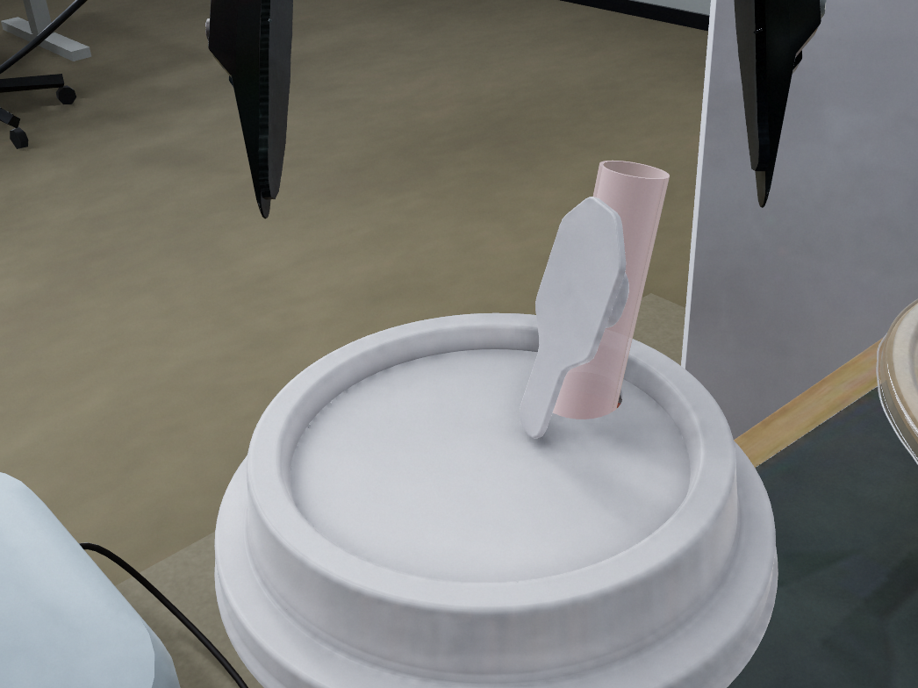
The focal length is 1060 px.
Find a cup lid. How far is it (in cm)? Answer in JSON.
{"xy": [605, 581], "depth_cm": 14.0}
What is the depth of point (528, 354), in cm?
19.6
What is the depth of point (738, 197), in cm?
114.1
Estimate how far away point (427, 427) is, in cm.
17.8
